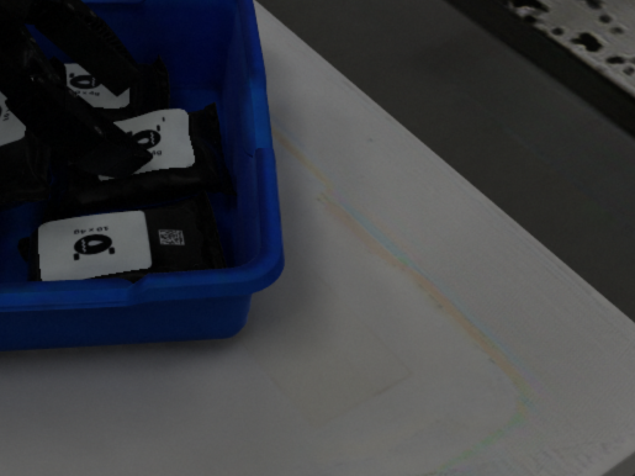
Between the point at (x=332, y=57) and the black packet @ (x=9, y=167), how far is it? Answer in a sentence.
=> The black packet @ (x=9, y=167) and the point at (x=332, y=57) are 163 cm apart.
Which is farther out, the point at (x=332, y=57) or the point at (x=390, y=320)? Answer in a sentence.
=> As for the point at (x=332, y=57) and the point at (x=390, y=320), the farther away is the point at (x=332, y=57).
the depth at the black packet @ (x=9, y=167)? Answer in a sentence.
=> The scene depth at the black packet @ (x=9, y=167) is 62 cm.
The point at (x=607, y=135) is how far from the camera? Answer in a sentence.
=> In camera coordinates, the point at (x=607, y=135) has a depth of 204 cm.
